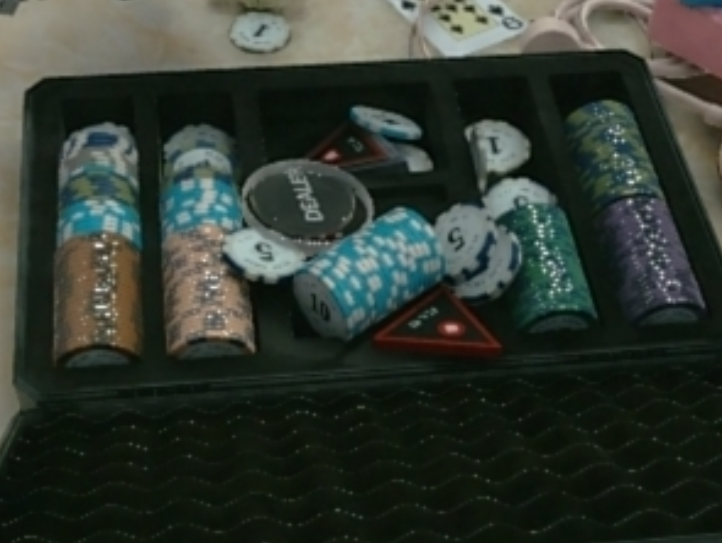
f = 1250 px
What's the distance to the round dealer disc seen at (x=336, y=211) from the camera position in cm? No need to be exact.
60
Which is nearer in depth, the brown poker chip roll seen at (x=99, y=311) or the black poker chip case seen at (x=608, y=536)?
black poker chip case
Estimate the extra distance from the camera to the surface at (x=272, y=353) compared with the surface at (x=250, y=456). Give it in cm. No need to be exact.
10
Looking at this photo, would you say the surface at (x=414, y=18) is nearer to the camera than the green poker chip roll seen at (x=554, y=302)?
No.
